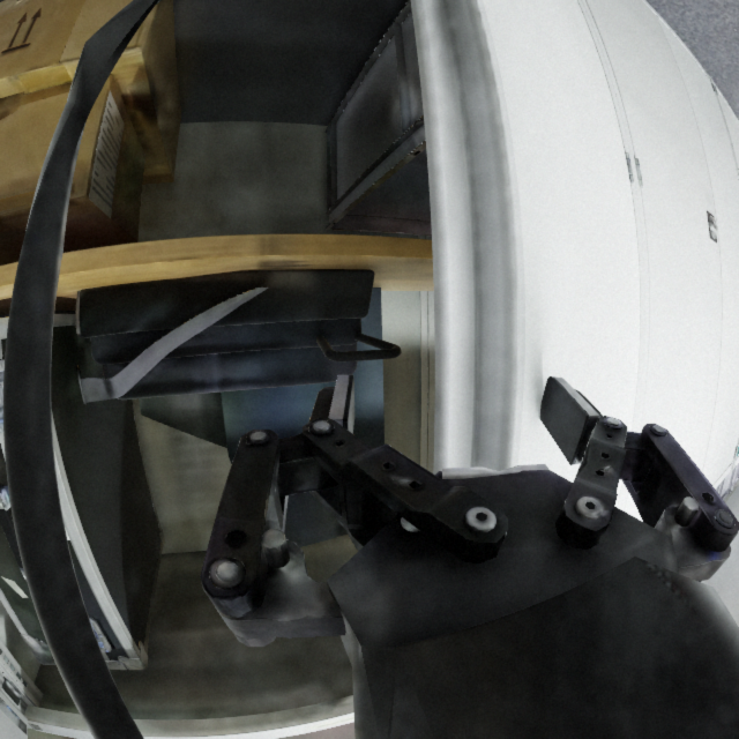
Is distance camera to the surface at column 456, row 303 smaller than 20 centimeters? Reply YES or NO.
YES

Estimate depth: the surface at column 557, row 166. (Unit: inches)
approx. 6.5 inches

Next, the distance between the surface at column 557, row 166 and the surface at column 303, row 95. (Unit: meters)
approx. 0.837 meters

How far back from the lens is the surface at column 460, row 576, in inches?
approx. 2.5 inches

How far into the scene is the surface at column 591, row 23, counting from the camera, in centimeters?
approx. 45.7 centimeters

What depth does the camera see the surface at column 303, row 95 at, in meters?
approx. 0.721 meters

